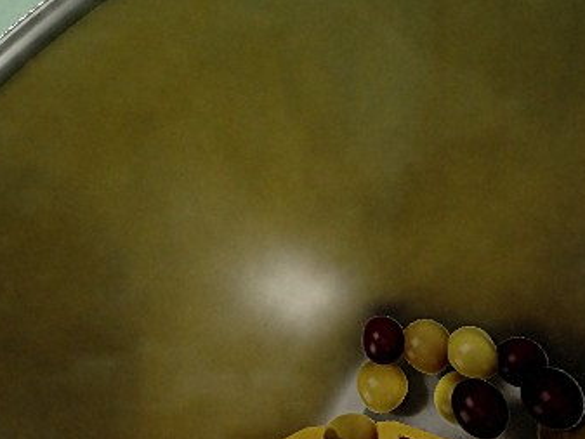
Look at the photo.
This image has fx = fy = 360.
Prompt: Depth estimate for the spot at (122, 387), please. Give it in centimetres.
Response: 10.4

Prompt: Depth estimate for the spot at (302, 294), please. Give it in centimetres.
Response: 11.4

Prompt: Depth estimate for the spot at (127, 104), please. Give it in centimetres.
Response: 8.7

